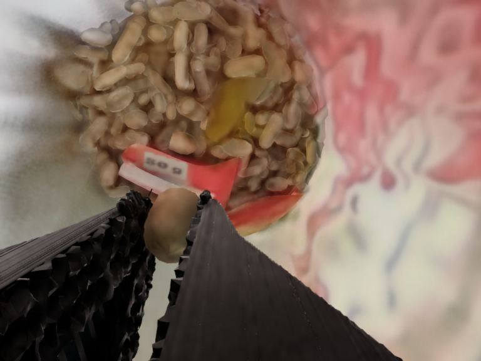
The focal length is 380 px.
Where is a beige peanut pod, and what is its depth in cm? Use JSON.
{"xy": [187, 140], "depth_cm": 25.4}
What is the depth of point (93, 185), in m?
0.267
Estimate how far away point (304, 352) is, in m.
0.029
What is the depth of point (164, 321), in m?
0.035
